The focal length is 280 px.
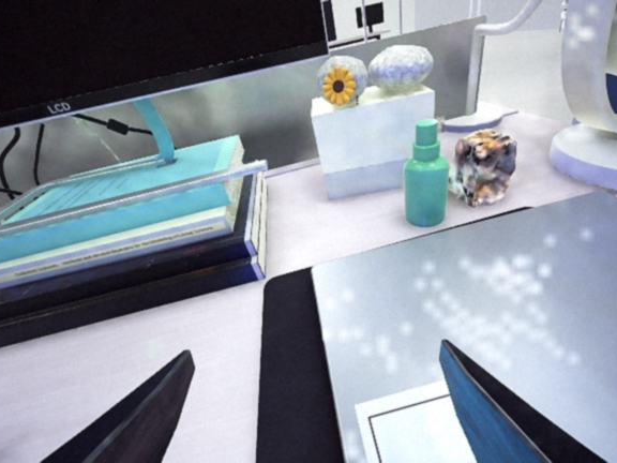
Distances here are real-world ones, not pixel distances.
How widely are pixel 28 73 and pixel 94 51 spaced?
6.3cm

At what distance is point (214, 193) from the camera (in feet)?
0.988

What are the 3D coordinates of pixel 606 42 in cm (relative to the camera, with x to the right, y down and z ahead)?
(28.3, -17.9, 24.1)

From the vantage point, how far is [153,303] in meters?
0.308

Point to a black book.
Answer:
(54,297)

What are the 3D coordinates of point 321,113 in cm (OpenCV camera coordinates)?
(1.9, -14.6, 34.4)

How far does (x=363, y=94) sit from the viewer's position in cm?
37.8

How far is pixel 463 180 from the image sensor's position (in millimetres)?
318

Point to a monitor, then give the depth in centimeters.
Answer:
(73, 51), 26.9 centimeters

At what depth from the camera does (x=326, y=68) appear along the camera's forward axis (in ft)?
1.055

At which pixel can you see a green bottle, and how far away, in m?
(432,196), 0.286 m

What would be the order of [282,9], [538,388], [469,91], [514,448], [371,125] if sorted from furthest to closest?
[469,91] > [371,125] > [282,9] > [538,388] > [514,448]

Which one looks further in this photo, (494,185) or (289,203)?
(289,203)

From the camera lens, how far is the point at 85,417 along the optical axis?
229mm

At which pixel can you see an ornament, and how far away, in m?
(334, 73), 0.299 m

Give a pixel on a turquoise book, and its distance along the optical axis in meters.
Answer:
[191,205], 0.305 meters

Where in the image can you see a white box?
(363, 185)

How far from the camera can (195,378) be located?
0.759ft

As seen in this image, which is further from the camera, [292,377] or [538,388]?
[292,377]

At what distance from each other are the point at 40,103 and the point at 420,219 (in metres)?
0.398

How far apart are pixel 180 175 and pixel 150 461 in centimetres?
31.6

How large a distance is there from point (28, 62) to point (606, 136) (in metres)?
0.622

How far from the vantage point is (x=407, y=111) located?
33.3cm
